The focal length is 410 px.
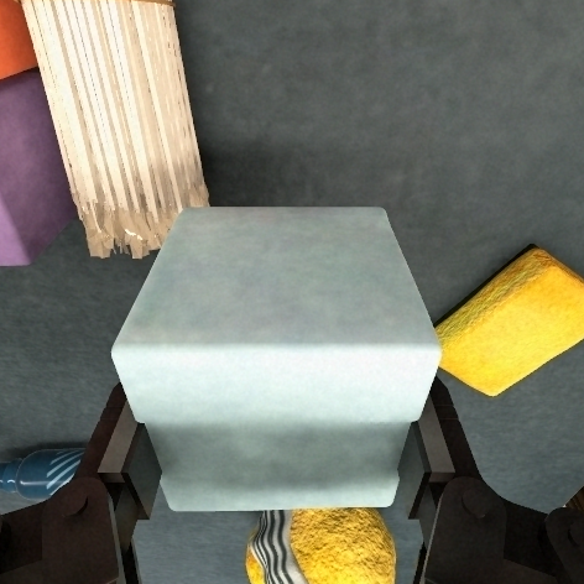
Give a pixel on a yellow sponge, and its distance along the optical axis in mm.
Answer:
(528, 298), 246 mm

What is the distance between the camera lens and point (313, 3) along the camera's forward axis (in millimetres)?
182

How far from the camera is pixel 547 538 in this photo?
77mm

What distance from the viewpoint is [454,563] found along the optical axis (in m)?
0.073

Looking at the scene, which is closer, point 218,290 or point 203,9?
point 218,290

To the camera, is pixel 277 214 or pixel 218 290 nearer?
pixel 218 290

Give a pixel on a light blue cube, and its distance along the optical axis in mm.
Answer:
[344,337], 87 mm

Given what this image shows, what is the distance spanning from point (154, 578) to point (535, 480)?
1.815ft

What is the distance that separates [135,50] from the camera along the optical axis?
157mm

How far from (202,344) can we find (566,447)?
44.8 centimetres

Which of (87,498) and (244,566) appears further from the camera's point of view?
(244,566)

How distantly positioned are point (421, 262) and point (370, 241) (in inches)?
6.36

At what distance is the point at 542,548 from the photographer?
0.079m

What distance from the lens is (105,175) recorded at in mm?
179

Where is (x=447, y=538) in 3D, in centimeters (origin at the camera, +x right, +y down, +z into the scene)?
(2.9, 4.6, 7.7)

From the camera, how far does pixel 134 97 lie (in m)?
0.163

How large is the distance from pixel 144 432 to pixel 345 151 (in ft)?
0.589

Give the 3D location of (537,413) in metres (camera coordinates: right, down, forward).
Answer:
(0.221, 0.110, 0.367)

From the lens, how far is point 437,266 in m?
0.270
